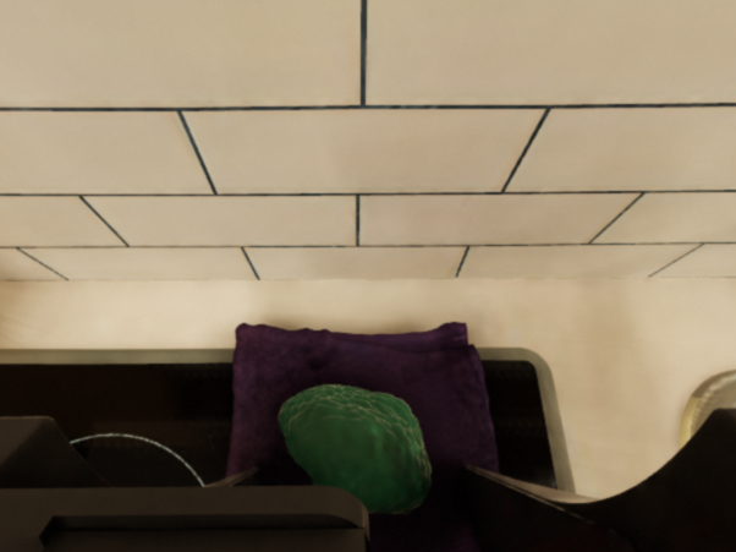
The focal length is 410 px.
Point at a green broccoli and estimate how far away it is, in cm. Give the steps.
Pixel: (358, 432)
Endpoints: (287, 449), (424, 449)
Size in pixels = 424 - 287 = 137 px
True size ≈ 4.2 cm
Depth = focal length · true size / size in pixels = 410 · 4.2 / 137 = 12.6 cm
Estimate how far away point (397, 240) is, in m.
0.171
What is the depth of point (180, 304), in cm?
20.3
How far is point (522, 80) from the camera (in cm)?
9.9
